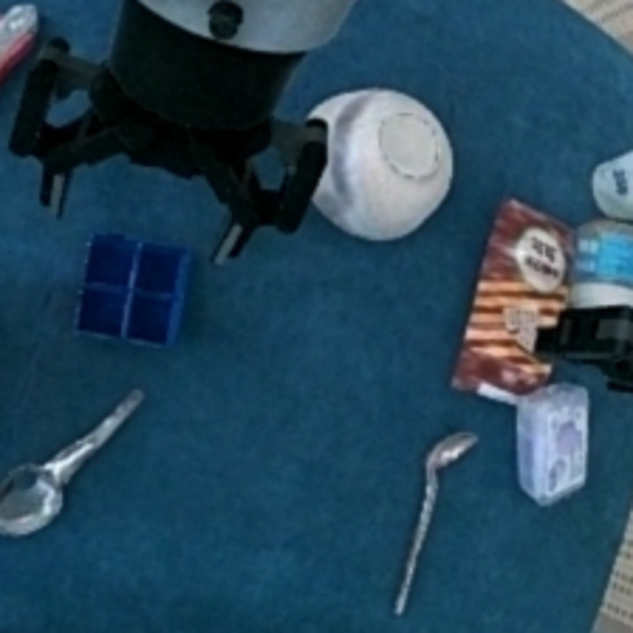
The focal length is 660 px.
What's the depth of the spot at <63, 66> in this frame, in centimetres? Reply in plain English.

The camera is 25.7 cm from the spot at <63, 66>.

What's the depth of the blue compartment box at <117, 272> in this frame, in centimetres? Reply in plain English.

The camera is 42.7 cm from the blue compartment box at <117, 272>.

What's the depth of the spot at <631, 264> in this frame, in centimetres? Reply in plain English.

The camera is 53.0 cm from the spot at <631, 264>.

